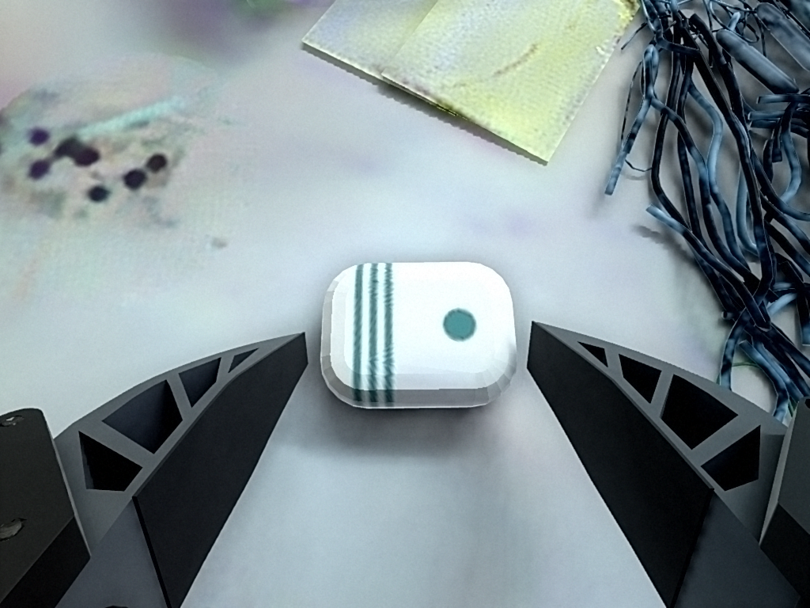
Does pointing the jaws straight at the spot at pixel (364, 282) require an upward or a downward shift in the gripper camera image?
Shift up, then it points at the spot at pixel (364, 282).
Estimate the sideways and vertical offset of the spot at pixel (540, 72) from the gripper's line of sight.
You'd go 2.1 inches right and 3.2 inches up.
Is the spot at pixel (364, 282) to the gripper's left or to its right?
I'm going with left.
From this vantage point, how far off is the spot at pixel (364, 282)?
The spot at pixel (364, 282) sits about 5.2 inches away.
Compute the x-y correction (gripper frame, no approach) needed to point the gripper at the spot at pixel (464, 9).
Move 0.9 inches right and 4.2 inches up to align with the spot at pixel (464, 9).
